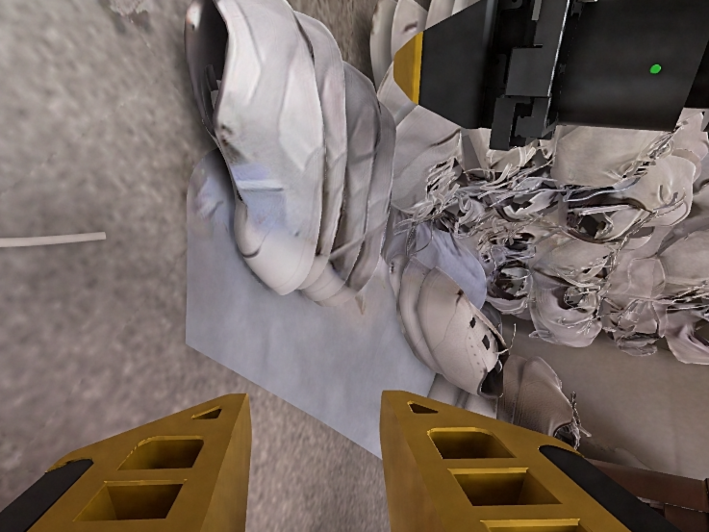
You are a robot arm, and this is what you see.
- Can you tell how far the point at [701, 243] is from the camera, in cm?
- 73.5 centimeters
- Is the point at [192, 520] further back in the scene than the point at [322, 372]? Yes or no?
- no
- How far is the point at [192, 520] from the point at [347, 389], in cm?
- 50.5 centimeters
